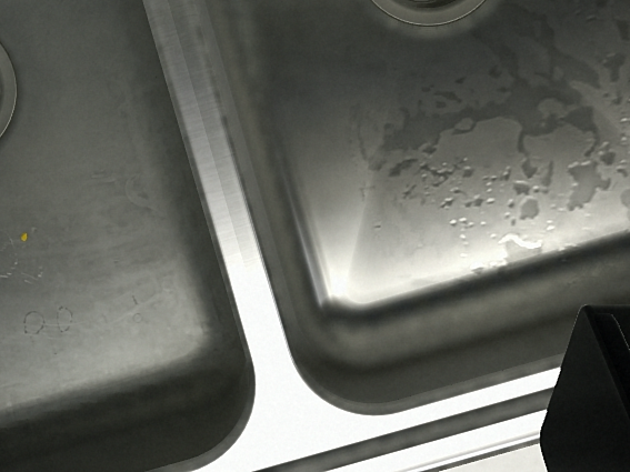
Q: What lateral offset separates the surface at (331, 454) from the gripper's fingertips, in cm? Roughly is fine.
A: For the surface at (331, 454): 4 centimeters right.
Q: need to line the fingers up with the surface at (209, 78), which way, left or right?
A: It's left for the surface at (209, 78).
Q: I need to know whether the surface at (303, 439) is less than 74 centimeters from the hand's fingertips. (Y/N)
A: Y.
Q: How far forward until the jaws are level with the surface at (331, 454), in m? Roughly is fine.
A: 0.24 meters ahead.
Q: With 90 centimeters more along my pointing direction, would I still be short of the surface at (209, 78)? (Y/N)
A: N.
